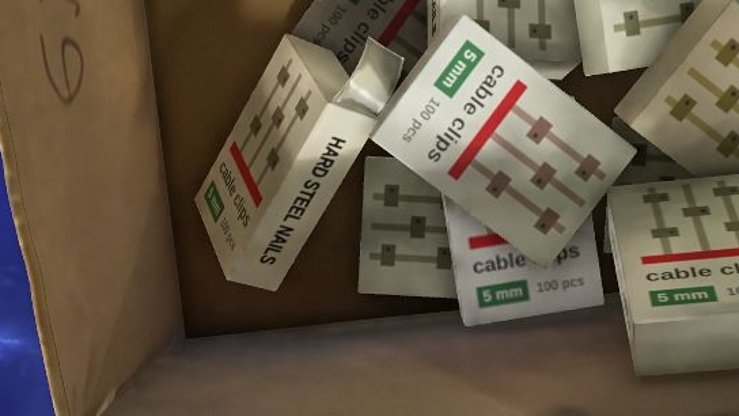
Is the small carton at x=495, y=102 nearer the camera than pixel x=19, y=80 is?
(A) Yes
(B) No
B

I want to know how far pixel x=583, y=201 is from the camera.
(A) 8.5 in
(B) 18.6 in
B

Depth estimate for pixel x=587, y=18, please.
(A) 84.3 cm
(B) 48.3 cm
B

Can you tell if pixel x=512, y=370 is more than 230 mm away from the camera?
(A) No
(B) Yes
B

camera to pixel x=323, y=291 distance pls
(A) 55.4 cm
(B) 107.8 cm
A

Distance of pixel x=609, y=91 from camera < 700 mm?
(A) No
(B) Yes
B

